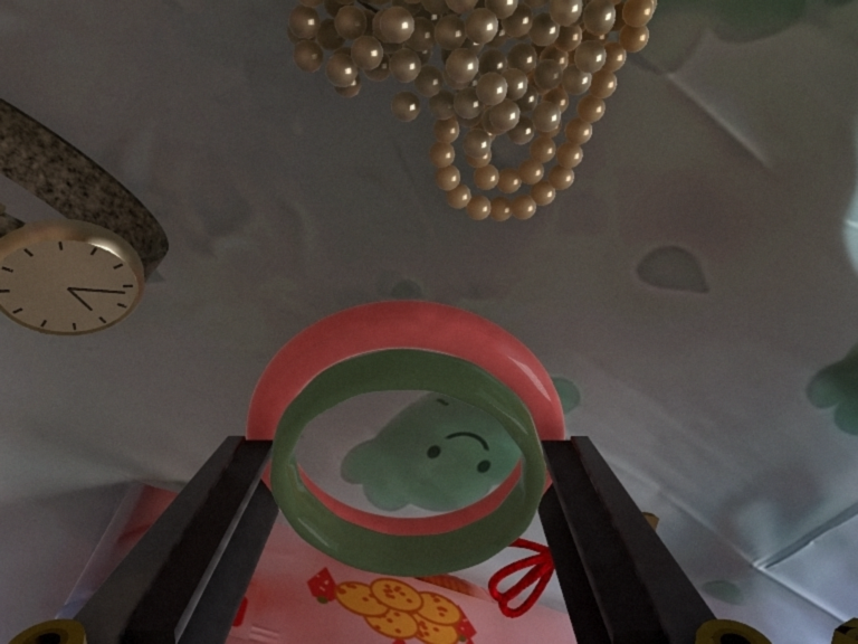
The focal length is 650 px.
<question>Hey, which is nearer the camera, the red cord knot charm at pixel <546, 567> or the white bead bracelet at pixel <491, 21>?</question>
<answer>The white bead bracelet</answer>
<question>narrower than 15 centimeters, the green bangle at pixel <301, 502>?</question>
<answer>Yes</answer>
